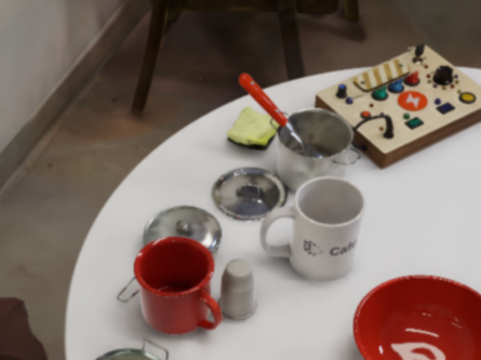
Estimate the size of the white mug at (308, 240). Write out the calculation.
Real span ≈ 12.0 cm
Opposite edges: (302, 275), (320, 177)
Apparent span = √((320 - 302)² + (275 - 177)²) = 100 px
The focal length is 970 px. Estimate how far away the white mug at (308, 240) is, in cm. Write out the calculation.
Distance = focal length · real span / apparent span = 970 · 12.0 / 100 = 116.4 cm
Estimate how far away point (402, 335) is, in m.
1.104
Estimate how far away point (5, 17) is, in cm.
213.1
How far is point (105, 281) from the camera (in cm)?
119.3
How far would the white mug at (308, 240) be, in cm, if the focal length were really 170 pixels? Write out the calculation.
Distance = focal length · real span / apparent span = 170 · 12.0 / 100 = 20.4 cm
